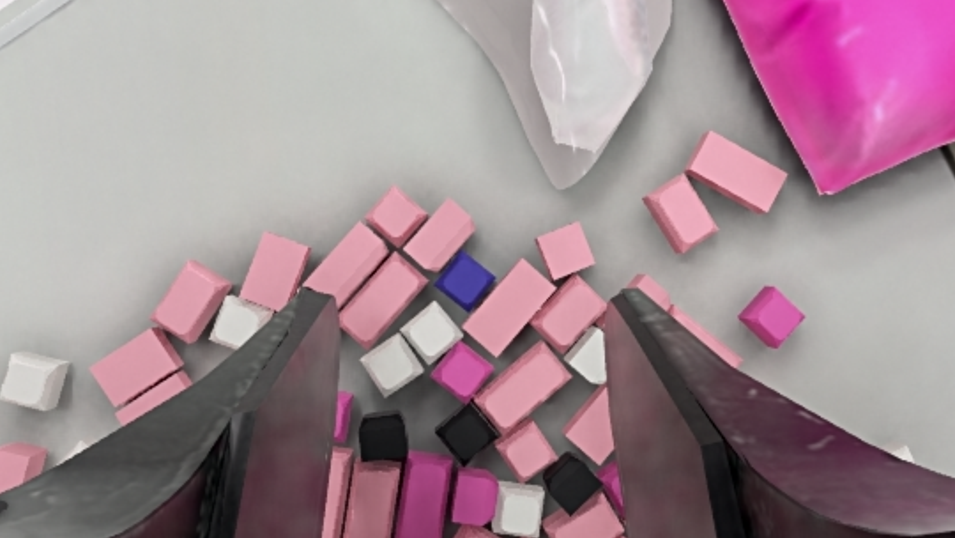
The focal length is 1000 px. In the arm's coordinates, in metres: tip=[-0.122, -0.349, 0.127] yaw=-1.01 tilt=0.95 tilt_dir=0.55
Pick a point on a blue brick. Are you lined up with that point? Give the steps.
Blue brick: at (458, 276)
Spot straight below the gripper: (461, 280)
Offset right in the picture ~ -0.001 m
Offset up in the picture ~ 0.001 m
Picture right, in the arm's axes = (cos(yaw), sin(yaw)) = (cos(-1.01), sin(-1.01)) = (0.532, -0.847)
Picture up, in the arm's axes = (-sin(yaw), cos(yaw)) = (0.847, 0.532)
Move = offset right * picture right + offset up * picture up = -0.001 * (0.532, -0.847) + 0.001 * (0.847, 0.532) = (0.000, 0.001) m
Goal = tip + move = (-0.122, -0.349) + (0.000, 0.001) = (-0.122, -0.348) m
Length of the move = sqrt(0.000**2 + 0.001**2) = 0.001 m
Lined up (within 0.02 m)? 0.001 < 0.02, so yes
